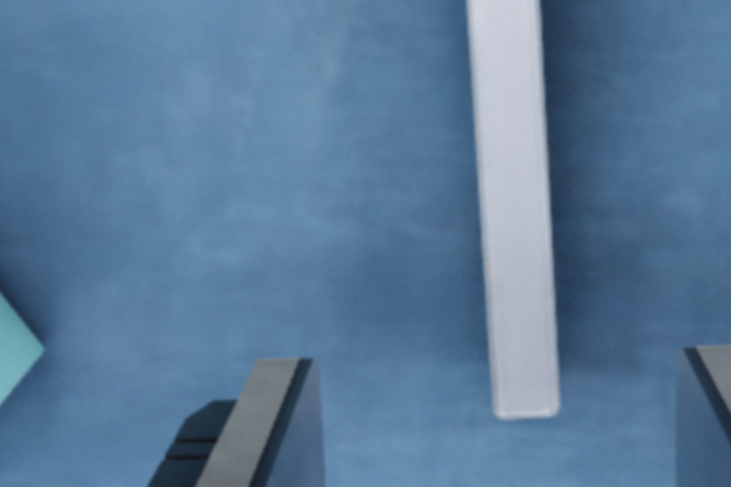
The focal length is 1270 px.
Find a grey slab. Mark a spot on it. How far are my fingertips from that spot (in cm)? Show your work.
Where the fingertips would meet: at (500, 444), depth ~ 15.0 cm
Grey slab: at (508, 203), depth ~ 21.9 cm
Forward = object depth - fingertip depth = 21.9 - 15.0 = 6.9 cm
Right of the fingertips ~ 0.2 cm
Down from the fingertips ~ -2.4 cm
Total distance = sqrt(forward**2 + right**2 + down**2) = sqrt(6.9**2 + 0.2**2 + (-2.4)**2) = 7.3 cm
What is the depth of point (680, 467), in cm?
15.3
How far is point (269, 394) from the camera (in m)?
0.14
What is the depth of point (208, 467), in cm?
12.2
